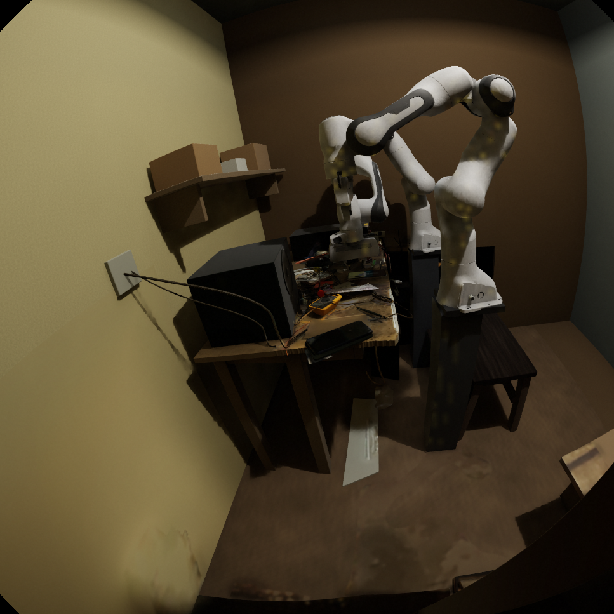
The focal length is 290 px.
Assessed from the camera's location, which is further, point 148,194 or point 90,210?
point 148,194

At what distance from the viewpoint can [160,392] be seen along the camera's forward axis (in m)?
0.795

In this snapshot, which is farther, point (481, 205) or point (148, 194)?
point (148, 194)

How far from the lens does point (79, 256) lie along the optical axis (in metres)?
0.545

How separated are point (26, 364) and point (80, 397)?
0.164m

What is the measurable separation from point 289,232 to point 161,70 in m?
1.203

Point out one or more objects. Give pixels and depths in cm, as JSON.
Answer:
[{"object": "dark grey flat slab", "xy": [310, 355], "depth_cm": 76.6}]

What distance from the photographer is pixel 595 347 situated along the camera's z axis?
129.4 cm

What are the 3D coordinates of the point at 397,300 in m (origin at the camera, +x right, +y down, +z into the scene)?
(0.578, -0.046, 1.797)

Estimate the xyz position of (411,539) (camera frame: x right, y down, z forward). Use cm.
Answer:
(38.3, 85.9, 77.8)

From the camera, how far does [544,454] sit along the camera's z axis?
0.878 m

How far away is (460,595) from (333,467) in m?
0.961

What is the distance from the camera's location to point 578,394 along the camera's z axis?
41.85 inches

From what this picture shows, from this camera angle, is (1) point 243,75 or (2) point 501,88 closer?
(2) point 501,88

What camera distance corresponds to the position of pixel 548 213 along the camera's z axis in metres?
1.357

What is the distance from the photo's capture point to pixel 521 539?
605mm

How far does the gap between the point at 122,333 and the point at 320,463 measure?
92.8 centimetres

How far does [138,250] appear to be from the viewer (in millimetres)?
759
